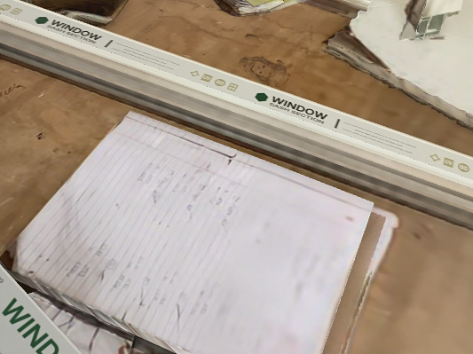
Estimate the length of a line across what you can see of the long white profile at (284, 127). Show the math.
Actual size ≈ 7.4 cm
Opposite edges: (275, 153), (296, 95)
Apparent size = √((296 − 275)² + (153 − 95)²) = 62 px
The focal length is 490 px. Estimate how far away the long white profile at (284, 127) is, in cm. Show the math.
Distance = focal length × actual size / apparent size = 490 × 7.4 / 62 = 58.5 cm
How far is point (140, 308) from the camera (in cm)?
43.8
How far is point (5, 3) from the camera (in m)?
0.637
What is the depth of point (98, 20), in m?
0.701
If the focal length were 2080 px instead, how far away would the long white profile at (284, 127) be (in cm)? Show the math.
Distance = focal length × actual size / apparent size = 2080 × 7.4 / 62 = 248.3 cm
